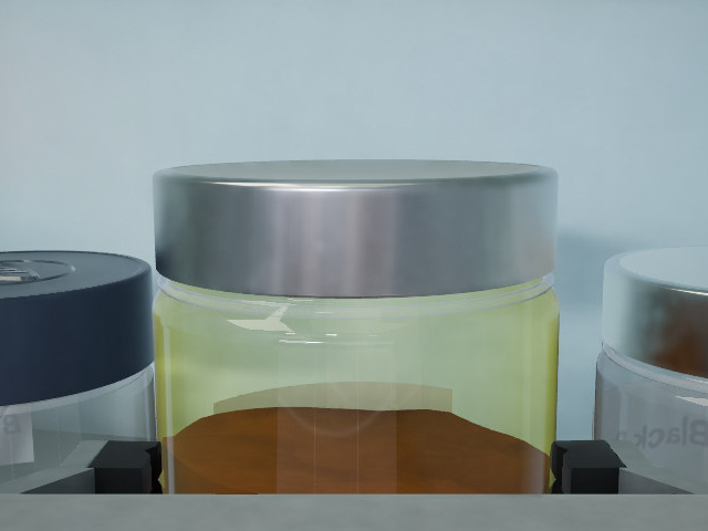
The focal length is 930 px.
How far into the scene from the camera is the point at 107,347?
24.8cm

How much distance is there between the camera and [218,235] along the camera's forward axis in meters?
0.152

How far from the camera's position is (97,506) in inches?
4.73

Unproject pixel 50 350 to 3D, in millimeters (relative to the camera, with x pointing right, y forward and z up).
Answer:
(-77, 236, -21)

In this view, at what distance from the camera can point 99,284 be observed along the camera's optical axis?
247 millimetres

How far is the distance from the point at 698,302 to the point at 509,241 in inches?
2.39

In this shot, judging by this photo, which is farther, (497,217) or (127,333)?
(127,333)

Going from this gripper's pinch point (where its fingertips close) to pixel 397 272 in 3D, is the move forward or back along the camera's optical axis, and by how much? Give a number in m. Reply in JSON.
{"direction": "back", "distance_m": 0.033}

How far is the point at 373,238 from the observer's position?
0.476 feet

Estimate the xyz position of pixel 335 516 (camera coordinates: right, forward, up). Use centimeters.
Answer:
(-0.2, 11.7, -3.2)

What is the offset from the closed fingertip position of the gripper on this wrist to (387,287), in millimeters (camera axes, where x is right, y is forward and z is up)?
(5, -33, 37)

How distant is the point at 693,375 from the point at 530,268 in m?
0.059

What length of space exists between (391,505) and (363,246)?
0.042 metres

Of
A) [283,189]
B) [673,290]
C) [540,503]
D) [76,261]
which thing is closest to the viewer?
[540,503]

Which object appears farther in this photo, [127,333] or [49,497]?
[127,333]

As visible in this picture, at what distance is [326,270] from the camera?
146mm

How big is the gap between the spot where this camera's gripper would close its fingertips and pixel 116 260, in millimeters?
141

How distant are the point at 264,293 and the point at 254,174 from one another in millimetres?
25

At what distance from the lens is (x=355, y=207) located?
0.144 m

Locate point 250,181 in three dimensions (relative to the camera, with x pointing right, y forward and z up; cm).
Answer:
(-1.6, 14.8, 1.3)

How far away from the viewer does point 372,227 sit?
0.145 metres

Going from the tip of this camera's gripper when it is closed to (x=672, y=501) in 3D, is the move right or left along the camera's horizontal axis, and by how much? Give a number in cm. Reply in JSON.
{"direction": "right", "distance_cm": 4.1}

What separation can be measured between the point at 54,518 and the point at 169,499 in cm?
1.5

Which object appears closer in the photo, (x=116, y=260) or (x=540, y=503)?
(x=540, y=503)

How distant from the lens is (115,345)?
0.821 ft

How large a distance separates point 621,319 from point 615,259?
0.079 ft

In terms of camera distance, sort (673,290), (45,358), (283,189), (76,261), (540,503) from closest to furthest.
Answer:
(540,503) → (283,189) → (673,290) → (45,358) → (76,261)
